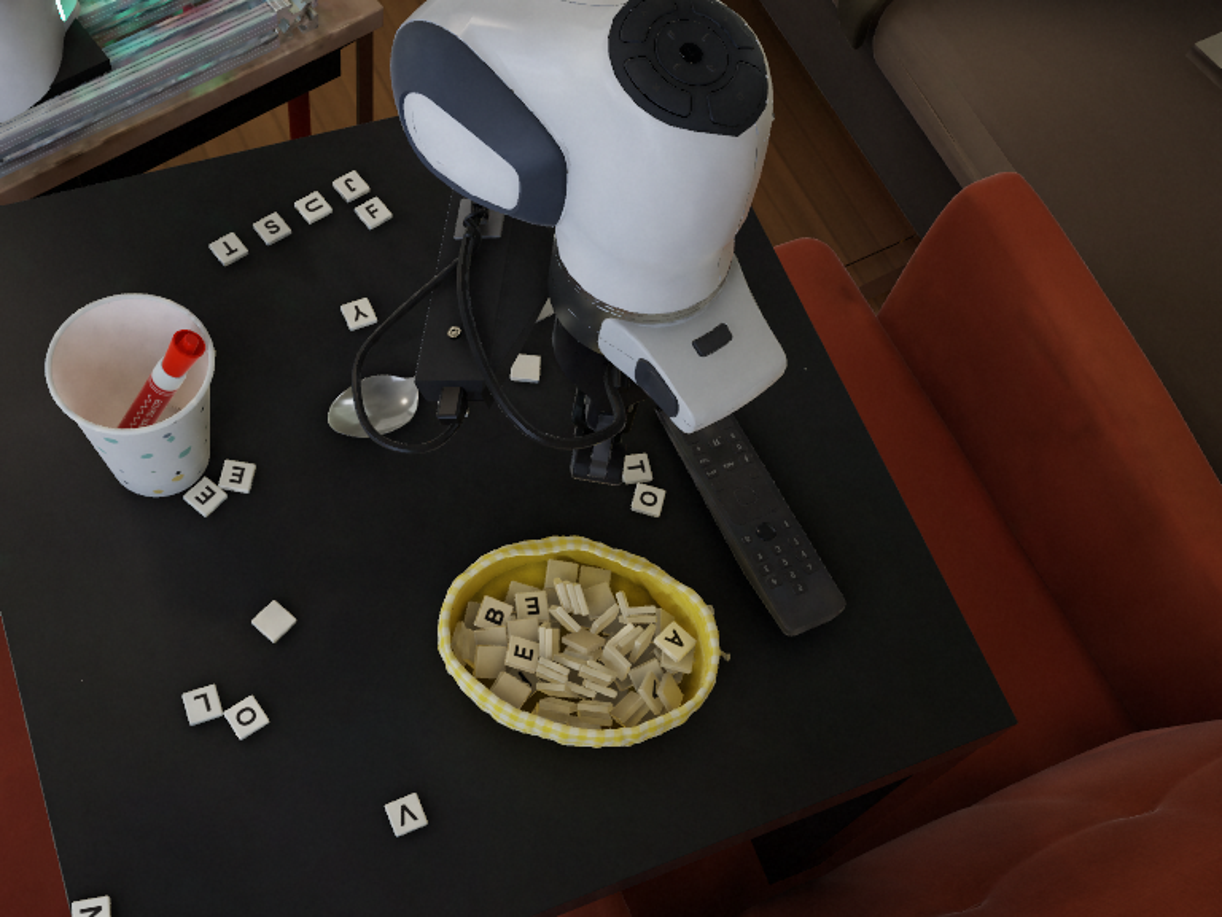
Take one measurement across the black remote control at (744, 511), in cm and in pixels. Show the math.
Physical size ≈ 4.5 cm
Endpoints: (719, 527), (779, 491)
Apparent size = √((779 − 719)² + (527 − 491)²) = 70 px
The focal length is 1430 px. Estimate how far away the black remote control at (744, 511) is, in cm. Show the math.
Depth = focal length × physical size / apparent size = 1430 × 4.5 / 70 = 91.9 cm
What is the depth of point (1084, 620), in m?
1.419
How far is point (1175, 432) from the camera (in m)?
1.272
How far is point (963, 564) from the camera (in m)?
1.442
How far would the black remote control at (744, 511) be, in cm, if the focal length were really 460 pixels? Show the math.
Depth = focal length × physical size / apparent size = 460 × 4.5 / 70 = 29.6 cm
